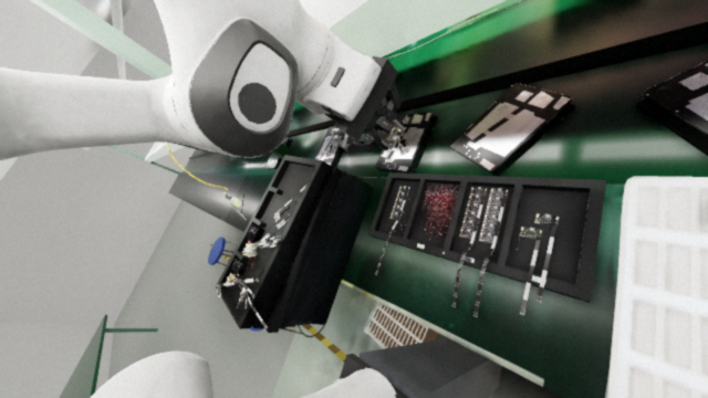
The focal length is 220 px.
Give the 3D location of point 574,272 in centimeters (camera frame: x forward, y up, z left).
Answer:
(40.6, -13.3, -40.0)

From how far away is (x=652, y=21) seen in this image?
505 millimetres

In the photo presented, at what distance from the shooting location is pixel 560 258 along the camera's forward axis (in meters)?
0.42

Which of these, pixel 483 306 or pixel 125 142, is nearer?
pixel 125 142

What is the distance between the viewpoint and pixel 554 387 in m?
0.38

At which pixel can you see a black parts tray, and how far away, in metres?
(552, 192), 0.470 metres

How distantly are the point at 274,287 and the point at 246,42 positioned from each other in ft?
1.88

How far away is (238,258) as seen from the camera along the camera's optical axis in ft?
2.39

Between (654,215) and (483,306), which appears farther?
(483,306)

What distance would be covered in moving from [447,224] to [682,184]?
1.164 ft

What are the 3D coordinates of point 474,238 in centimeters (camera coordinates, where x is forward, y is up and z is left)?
(52.9, -9.3, -28.3)

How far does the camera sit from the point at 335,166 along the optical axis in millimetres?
1043

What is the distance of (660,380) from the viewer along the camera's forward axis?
0.26m

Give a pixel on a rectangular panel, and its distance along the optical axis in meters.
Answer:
(529, 113), 0.562 meters

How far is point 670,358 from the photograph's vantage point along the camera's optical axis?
0.26 m

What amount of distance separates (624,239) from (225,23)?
1.787 feet

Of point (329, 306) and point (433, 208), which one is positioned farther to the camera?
point (329, 306)

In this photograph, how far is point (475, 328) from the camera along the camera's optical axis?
0.47 m

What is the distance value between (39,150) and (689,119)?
874 mm
